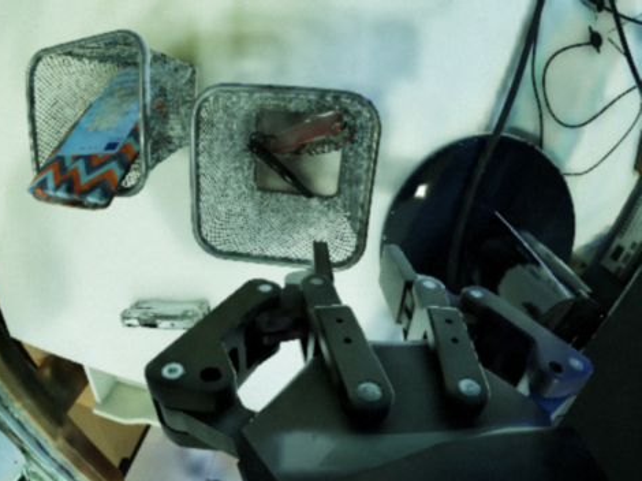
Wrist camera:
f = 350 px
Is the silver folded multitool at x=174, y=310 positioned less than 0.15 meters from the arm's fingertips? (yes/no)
no
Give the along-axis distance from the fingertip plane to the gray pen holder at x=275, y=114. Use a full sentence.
Counting only the direction the gripper points, the gray pen holder at x=275, y=114 is ahead of the jaw tips by 0.131 meters.
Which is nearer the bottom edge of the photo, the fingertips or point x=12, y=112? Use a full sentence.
The fingertips are closer to the bottom edge than point x=12, y=112.
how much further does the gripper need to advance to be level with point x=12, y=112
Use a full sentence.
The fingertips would come level with point x=12, y=112 after a forward move of 0.166 meters.
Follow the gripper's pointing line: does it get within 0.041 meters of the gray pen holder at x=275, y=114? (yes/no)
no
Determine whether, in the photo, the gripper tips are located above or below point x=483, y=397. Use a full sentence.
In the photo, the gripper tips are above point x=483, y=397.
